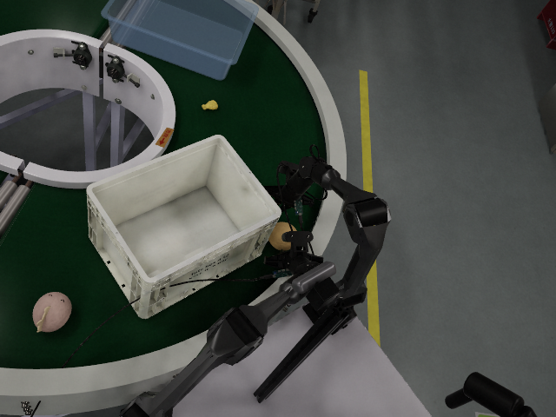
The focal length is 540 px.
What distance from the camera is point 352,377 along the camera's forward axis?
1496 mm

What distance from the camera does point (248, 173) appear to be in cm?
145.1

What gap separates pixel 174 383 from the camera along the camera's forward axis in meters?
1.136

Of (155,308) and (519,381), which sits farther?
(519,381)

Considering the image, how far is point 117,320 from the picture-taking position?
4.540ft

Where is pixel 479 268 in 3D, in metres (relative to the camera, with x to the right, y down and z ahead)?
(1.047, 0.310, 2.837)

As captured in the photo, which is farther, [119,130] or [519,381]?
[519,381]

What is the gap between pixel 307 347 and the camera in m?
1.059

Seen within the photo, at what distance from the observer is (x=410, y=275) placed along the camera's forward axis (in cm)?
269.6

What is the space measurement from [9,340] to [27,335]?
0.040 m

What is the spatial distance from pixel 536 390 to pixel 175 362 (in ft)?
6.385

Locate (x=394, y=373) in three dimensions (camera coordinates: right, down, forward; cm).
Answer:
(33.0, 46.4, 153.7)

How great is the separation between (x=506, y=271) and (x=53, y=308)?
2358mm

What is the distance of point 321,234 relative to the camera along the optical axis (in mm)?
1645

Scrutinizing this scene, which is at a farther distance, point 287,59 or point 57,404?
point 287,59

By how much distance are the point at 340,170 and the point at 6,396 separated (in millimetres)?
1140

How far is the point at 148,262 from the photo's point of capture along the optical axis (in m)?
1.482
